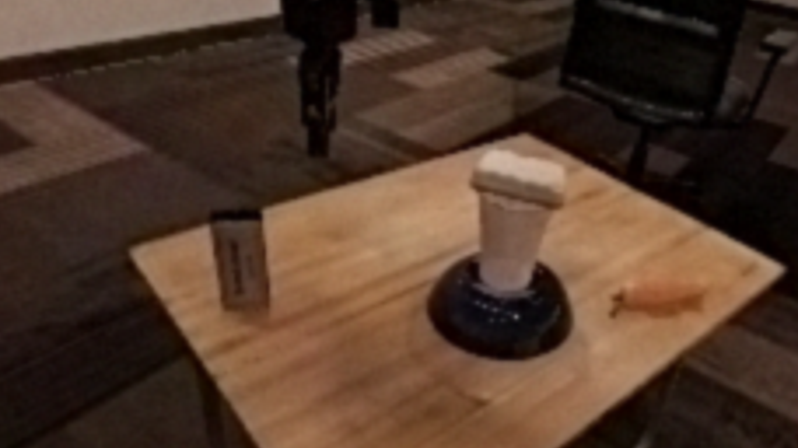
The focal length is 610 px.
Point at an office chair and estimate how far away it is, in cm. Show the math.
Pixel: (645, 43)
Opposite edges: (564, 52), (762, 94)
Span in the image = √((762 − 564)² + (94 − 52)²) = 202 px
Real span ≈ 55.6 cm
Depth = focal length × real span / span in the image = 610 × 55.6 / 202 = 167.9 cm
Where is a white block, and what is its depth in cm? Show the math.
Pixel: (505, 180)
Opposite edges: (476, 166), (566, 189)
Span in the image = √((566 − 476)² + (189 − 166)²) = 93 px
Real span ≈ 10.7 cm
Depth = focal length × real span / span in the image = 610 × 10.7 / 93 = 70.2 cm
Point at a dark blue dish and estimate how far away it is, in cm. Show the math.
Pixel: (540, 316)
Opposite edges: (427, 299), (573, 316)
Span in the image = √((573 − 427)² + (316 − 299)²) = 147 px
Real span ≈ 18.9 cm
Depth = focal length × real span / span in the image = 610 × 18.9 / 147 = 78.4 cm
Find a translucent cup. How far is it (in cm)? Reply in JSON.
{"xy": [509, 218], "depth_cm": 70.4}
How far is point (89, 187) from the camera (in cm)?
192.8
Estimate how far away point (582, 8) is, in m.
1.638
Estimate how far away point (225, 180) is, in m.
2.050
